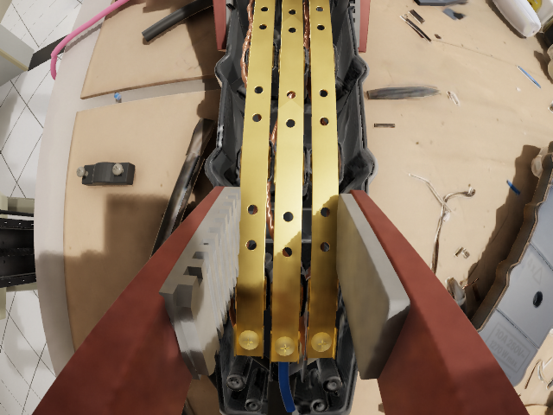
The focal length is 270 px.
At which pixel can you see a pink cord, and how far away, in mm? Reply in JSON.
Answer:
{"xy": [53, 71], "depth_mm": 132}

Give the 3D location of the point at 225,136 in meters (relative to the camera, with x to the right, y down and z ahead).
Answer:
(-0.016, -0.022, 0.082)

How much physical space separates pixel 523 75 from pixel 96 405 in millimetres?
231

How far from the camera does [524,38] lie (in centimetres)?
11.7

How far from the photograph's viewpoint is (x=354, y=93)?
8.2cm

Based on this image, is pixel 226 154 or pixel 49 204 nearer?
pixel 226 154

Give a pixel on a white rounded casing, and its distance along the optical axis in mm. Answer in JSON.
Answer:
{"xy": [514, 14], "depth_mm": 106}

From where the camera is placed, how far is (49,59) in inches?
39.37

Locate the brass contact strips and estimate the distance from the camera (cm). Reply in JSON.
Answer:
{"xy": [319, 343], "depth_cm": 6.3}

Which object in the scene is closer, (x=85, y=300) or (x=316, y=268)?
(x=316, y=268)

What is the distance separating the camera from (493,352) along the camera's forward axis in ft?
0.268

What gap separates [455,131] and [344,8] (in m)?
0.079

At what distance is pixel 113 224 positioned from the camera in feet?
0.370

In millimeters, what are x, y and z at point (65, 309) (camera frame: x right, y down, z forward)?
(-118, 56, 113)

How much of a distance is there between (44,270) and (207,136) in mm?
124

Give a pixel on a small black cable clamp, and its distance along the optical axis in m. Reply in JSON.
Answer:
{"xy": [114, 175], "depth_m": 0.105}

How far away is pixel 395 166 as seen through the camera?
0.111 m

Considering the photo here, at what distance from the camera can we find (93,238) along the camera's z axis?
0.369 feet

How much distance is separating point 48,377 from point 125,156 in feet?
5.195

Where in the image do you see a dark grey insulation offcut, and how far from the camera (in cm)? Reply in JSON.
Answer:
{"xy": [389, 95], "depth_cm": 11.2}

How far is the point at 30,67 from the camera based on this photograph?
1.005m
